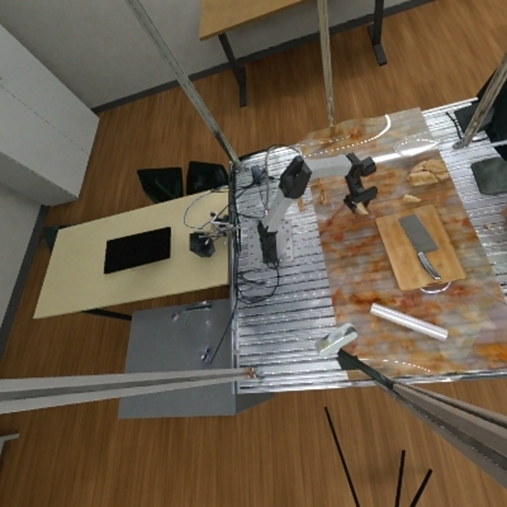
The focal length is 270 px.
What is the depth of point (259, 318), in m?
1.160
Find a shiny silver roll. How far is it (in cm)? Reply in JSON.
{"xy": [391, 316], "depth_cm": 98.9}
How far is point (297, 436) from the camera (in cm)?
160.8
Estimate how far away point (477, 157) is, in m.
1.177
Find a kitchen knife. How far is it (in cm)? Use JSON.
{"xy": [411, 230], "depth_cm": 110.5}
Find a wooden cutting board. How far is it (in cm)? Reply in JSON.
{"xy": [453, 270], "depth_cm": 101.3}
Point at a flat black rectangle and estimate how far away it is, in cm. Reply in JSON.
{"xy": [121, 259], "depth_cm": 150.5}
